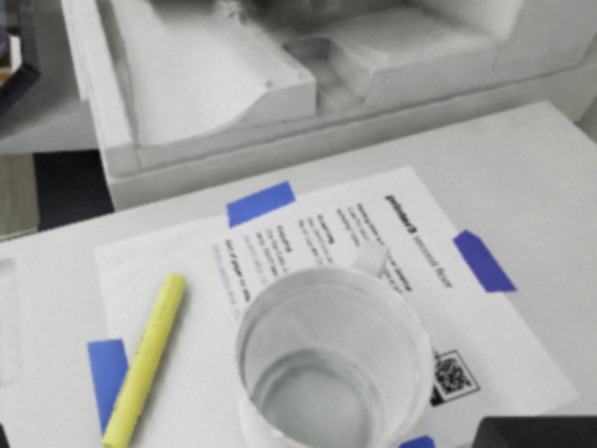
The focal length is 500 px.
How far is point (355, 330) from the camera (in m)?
0.28
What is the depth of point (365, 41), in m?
0.47
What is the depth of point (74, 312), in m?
0.36
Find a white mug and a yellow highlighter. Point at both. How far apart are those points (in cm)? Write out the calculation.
White mug: at (293, 360), depth: about 30.6 cm
Yellow highlighter: at (131, 404), depth: about 29.9 cm
Gap in the image plane: about 10.1 cm
Depth gap = 30.6 - 29.9 = 0.7 cm
Straight-line distance = sqrt(gap in the image plane^2 + depth gap^2) = sqrt(10.1^2 + 0.7^2) = 10.1 cm
